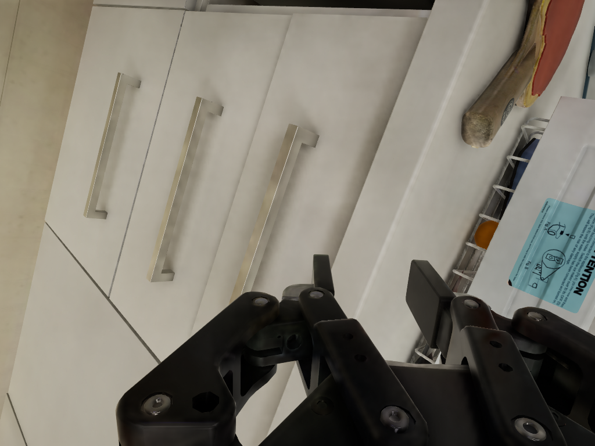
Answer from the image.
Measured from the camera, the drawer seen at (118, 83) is 557 millimeters away.
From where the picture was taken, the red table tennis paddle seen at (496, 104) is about 272 millimeters away.
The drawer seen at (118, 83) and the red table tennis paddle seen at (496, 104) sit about 523 millimeters from each other.
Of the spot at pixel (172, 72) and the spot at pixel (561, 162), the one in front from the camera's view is the spot at pixel (561, 162).
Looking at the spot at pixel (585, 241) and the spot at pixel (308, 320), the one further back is the spot at pixel (585, 241).
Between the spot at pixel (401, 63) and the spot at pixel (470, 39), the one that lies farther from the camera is the spot at pixel (401, 63).
